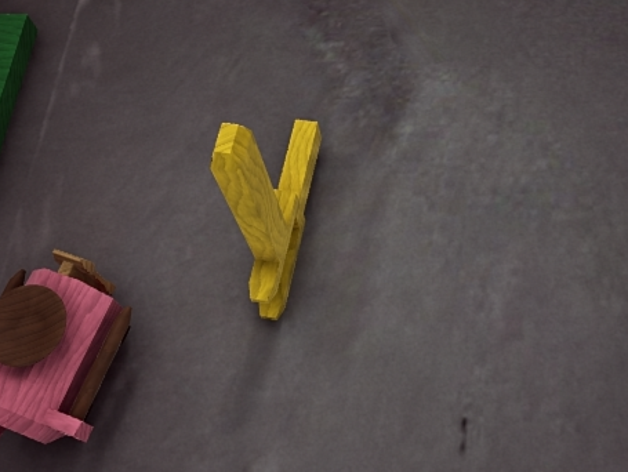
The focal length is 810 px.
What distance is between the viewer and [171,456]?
0.376 metres

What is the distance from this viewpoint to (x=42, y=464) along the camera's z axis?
0.383 metres

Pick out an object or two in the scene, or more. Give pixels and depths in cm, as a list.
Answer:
- pig (32, 329): 35.5 cm
- yellow wooden lever (272, 238): 35.6 cm

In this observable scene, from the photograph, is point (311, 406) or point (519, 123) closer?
point (311, 406)

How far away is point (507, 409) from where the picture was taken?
36.6 centimetres

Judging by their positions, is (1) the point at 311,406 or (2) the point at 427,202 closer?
(1) the point at 311,406

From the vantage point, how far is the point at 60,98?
471mm

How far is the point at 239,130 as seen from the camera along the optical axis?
0.970 ft

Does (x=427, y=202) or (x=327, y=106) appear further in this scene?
(x=327, y=106)

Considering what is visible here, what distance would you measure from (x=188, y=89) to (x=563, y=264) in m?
0.228

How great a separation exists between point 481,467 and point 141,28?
315 millimetres

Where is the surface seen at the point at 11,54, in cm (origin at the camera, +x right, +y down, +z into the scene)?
(-17.5, -10.5, 46.8)

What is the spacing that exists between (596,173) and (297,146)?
0.499 feet

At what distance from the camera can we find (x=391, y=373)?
1.245 feet

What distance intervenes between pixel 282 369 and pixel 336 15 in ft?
0.692

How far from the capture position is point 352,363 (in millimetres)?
384

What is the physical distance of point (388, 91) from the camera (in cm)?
44.4

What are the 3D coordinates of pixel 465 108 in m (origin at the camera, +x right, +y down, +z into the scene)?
(0.081, -0.068, 0.434)
